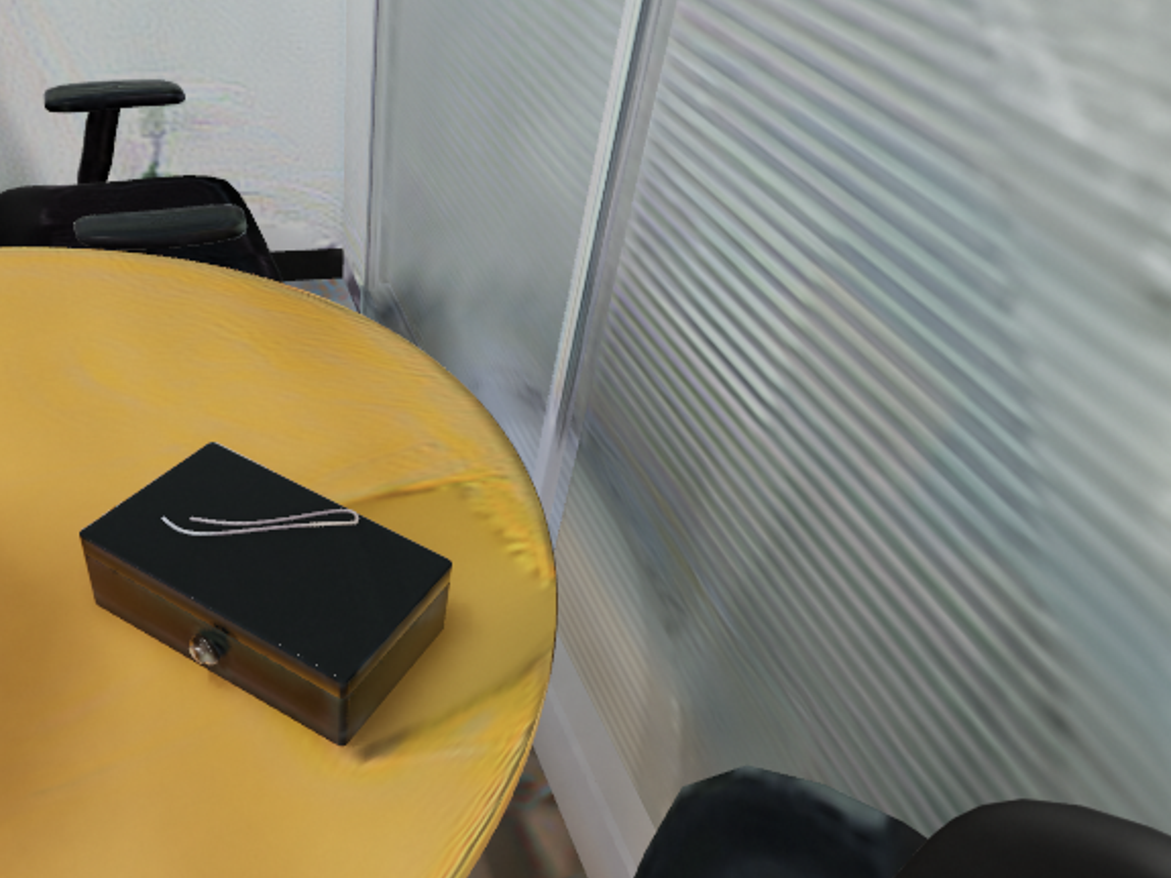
Input: For a 0.4 metres opening, is the black box at (335, 626) narrow enough? (yes/no)
Output: yes
Input: What's the end-to-end length of the black box at (335, 626) in metres?
Output: 0.257
